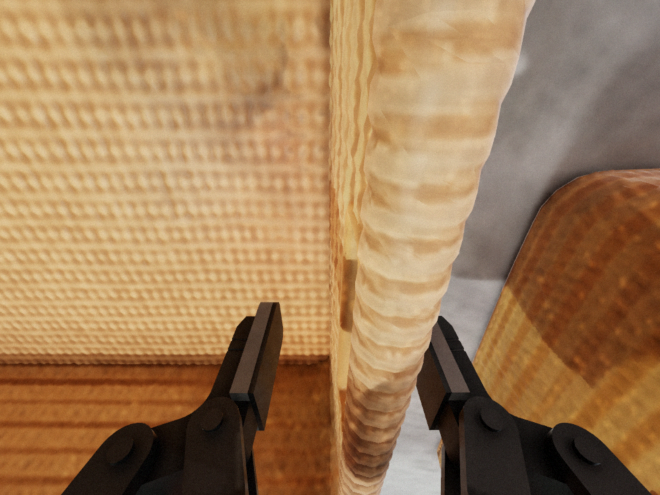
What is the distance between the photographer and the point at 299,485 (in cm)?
16.9

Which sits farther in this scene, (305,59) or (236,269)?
(236,269)

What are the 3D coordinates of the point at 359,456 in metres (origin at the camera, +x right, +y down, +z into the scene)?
(0.008, 0.053, 0.065)

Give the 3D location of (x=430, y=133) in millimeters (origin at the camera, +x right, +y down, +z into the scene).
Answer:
(10, -11, 25)

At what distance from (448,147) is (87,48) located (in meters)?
0.170

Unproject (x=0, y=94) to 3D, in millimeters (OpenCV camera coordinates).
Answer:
(-159, -74, 125)

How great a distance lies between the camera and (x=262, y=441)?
0.189m

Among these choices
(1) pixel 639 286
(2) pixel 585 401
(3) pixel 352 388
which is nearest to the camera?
(3) pixel 352 388

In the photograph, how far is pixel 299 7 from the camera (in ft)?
0.355

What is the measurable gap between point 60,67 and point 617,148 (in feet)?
0.943

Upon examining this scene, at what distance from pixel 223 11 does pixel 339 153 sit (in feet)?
0.266

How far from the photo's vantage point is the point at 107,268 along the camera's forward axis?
7.06 inches

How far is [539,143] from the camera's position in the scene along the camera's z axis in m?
0.143

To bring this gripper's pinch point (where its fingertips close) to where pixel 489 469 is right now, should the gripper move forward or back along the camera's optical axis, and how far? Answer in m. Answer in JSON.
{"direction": "back", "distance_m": 0.049}

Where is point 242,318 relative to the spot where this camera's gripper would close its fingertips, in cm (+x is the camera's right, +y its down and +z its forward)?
(-7.5, 2.5, 10.1)

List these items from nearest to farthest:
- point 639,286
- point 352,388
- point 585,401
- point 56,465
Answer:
1. point 352,388
2. point 639,286
3. point 585,401
4. point 56,465

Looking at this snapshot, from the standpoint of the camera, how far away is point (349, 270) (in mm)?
91

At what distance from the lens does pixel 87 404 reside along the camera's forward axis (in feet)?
0.684

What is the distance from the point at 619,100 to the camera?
0.434 ft

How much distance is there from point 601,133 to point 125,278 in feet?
1.010

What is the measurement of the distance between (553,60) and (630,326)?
0.417ft

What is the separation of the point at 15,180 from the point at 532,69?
28.2 cm

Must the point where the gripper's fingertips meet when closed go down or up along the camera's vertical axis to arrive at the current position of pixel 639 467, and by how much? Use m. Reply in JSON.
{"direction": "down", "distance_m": 0.066}

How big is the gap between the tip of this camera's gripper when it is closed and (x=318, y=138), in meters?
0.094

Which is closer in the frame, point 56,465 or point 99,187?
point 99,187

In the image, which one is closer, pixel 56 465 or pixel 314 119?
pixel 314 119

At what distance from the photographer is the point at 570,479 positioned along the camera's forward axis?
5.6 cm
